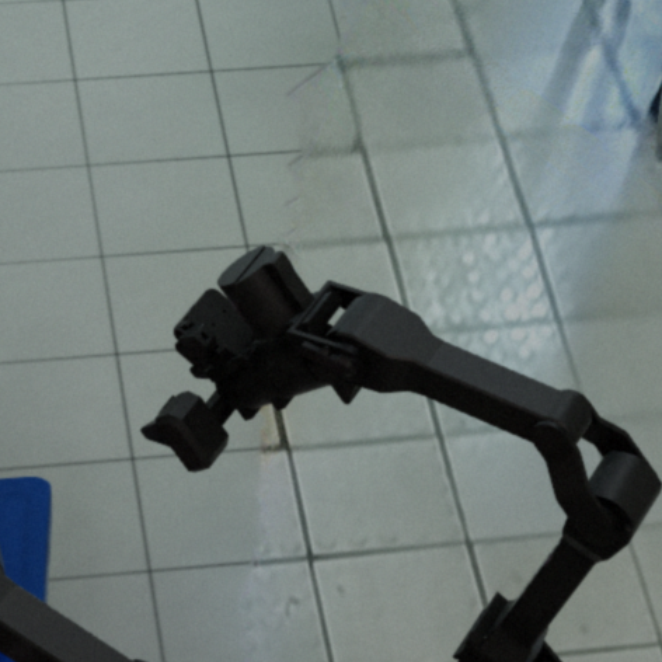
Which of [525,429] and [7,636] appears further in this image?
[525,429]

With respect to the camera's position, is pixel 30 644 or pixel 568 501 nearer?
pixel 30 644

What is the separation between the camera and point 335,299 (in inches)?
106.12

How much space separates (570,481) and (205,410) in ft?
1.105

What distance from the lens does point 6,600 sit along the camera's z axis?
2384mm

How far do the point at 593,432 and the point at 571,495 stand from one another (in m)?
0.069

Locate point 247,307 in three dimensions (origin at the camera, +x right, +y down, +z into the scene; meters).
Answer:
(-0.071, -0.020, 2.679)

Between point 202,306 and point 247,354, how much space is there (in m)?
0.060

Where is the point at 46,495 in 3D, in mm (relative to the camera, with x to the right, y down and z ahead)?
(-299, 174, 3315)

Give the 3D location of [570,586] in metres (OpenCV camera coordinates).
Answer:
(0.207, 0.221, 2.715)

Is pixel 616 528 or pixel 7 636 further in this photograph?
pixel 616 528

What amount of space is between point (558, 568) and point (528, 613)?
0.073 m

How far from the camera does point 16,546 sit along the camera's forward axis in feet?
10.707

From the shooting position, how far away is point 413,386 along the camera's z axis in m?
2.655

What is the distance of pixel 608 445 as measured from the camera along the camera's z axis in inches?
105.09

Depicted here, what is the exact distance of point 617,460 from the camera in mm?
2648

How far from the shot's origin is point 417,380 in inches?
104.28

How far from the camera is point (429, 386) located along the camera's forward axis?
2645 mm

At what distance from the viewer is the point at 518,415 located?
2.617 meters

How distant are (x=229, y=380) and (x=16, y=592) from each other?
1.379 feet

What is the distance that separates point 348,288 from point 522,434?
0.204m
